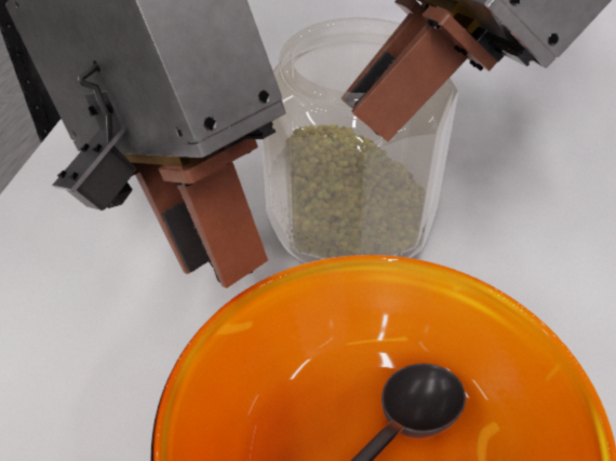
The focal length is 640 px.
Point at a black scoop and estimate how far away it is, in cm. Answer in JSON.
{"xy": [419, 400], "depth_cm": 34.8}
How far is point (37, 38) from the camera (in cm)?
31.3
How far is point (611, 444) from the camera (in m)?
0.27
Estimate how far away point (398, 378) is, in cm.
34.6
